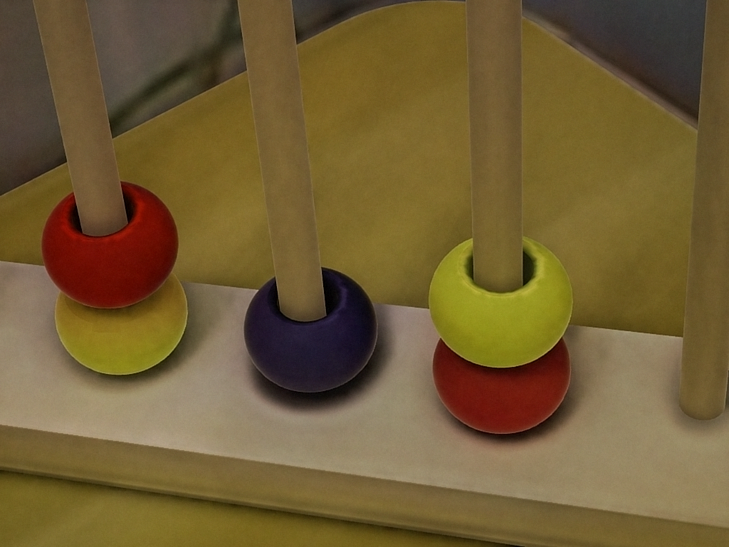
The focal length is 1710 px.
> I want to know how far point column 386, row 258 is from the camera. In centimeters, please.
around 41.8 cm
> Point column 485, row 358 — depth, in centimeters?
around 33.3 cm
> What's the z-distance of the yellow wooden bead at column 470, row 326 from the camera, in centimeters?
around 32.9 cm
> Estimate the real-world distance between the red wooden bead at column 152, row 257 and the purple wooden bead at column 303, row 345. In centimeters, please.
around 3.6 cm
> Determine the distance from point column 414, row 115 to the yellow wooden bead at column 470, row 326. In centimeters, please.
around 13.7 cm
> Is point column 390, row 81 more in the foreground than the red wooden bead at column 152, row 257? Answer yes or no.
no
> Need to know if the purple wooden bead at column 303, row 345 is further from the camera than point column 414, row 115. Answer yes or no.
no
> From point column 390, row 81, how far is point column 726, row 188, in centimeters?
around 17.4 cm
